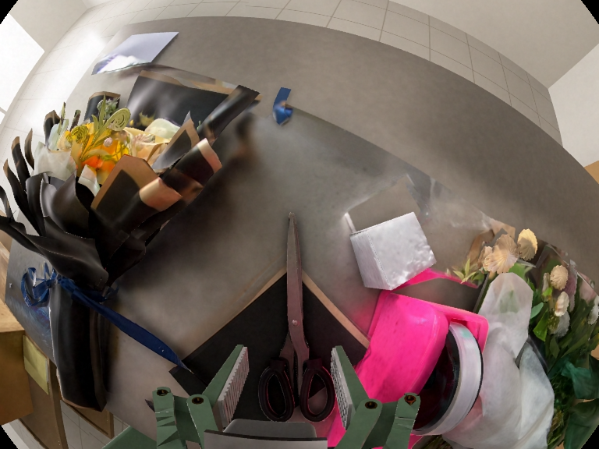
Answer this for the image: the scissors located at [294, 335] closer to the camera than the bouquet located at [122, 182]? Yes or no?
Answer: No
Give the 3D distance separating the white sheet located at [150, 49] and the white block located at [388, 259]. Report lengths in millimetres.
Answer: 438
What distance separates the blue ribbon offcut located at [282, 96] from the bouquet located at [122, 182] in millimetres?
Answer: 206
